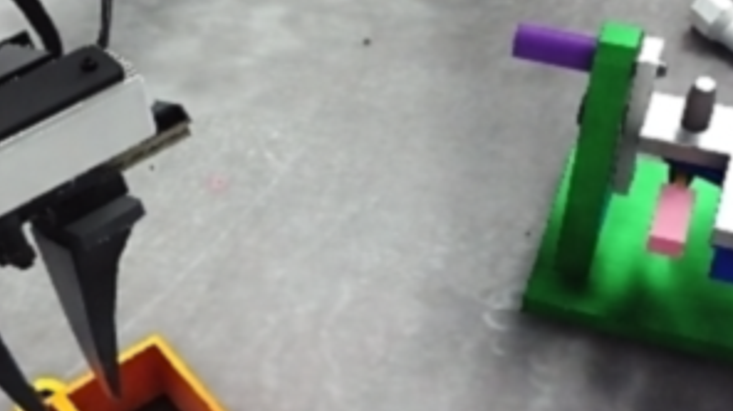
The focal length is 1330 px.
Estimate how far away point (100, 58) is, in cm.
40.0
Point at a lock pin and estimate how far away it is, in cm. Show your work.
Location: (541, 50)
Endpoints: (512, 39), (594, 55)
Apparent size = sqrt((594 - 512)**2 + (55 - 39)**2) = 84 px
Physical size ~ 3.4 cm
Depth = focal length * physical size / apparent size = 1330 * 3.4 / 84 = 53.8 cm
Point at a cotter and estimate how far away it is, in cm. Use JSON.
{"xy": [677, 204], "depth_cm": 55.6}
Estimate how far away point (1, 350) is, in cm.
47.4
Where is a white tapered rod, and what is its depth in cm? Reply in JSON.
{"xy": [709, 18], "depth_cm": 70.7}
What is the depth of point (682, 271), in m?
0.610
